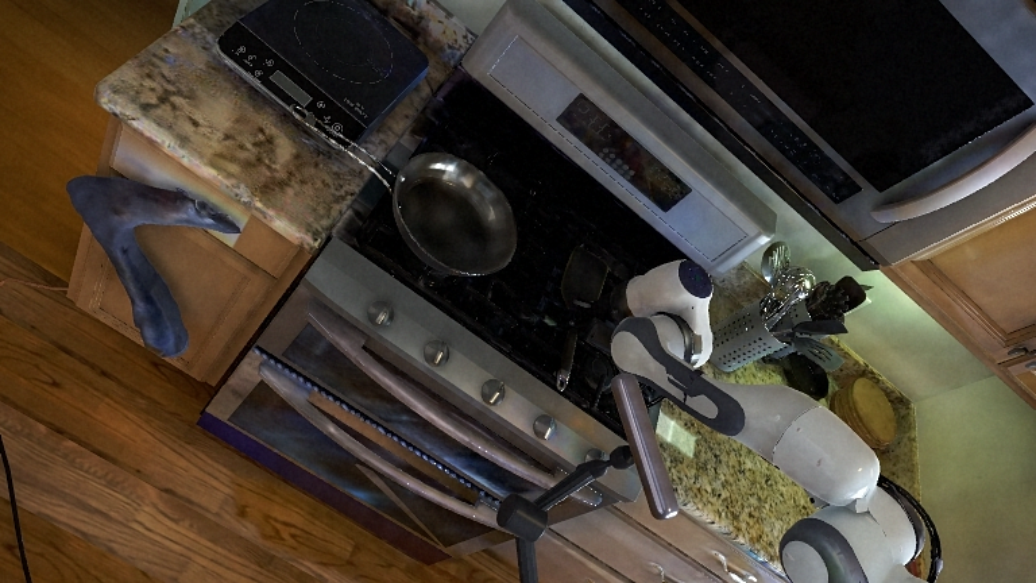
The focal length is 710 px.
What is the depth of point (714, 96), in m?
1.087
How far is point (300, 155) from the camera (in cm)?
129.3
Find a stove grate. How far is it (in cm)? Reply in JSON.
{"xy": [542, 316], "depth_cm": 142.7}
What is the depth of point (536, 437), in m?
1.326
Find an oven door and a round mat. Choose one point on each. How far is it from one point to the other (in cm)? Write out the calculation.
Oven door: at (398, 487), depth ≈ 170.5 cm
Round mat: at (873, 416), depth ≈ 186.4 cm
Gap in the image plane ≈ 122.3 cm
Depth gap = 186.4 − 170.5 = 15.9 cm
Distance = √(gap in the image plane² + depth gap²) = √(122.3² + 15.9²) = 123.3 cm
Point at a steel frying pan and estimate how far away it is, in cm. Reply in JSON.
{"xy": [433, 217], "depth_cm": 136.8}
